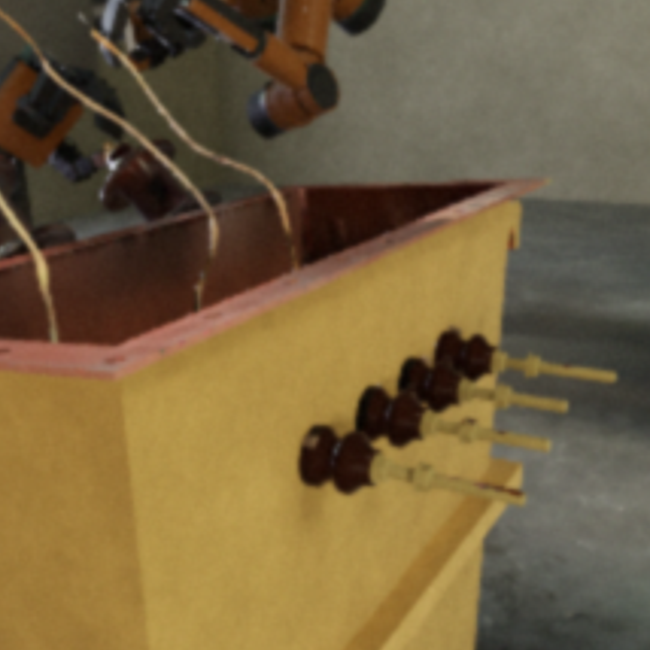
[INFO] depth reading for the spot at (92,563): 53.2 cm
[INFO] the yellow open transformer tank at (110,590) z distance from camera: 53.1 cm
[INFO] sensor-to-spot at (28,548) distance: 55.7 cm
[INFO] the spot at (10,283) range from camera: 79.4 cm
